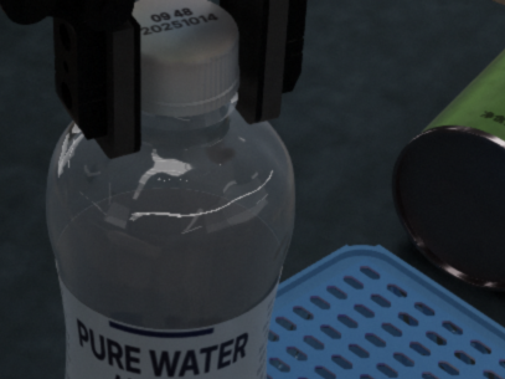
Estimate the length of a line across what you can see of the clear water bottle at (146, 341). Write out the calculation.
True size ≈ 5.1 cm
Endpoints: (65, 344), (267, 339)
Apparent size = √((267 - 65)² + (344 - 339)²) = 202 px
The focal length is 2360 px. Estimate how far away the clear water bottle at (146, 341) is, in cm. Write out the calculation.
Distance from the camera = focal length · true size / apparent size = 2360 · 5.1 / 202 = 59.6 cm
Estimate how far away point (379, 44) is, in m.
1.026
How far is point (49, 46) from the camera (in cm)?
100.1
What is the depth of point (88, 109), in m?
0.538
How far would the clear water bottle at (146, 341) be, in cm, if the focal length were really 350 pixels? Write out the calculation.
Distance from the camera = focal length · true size / apparent size = 350 · 5.1 / 202 = 8.8 cm
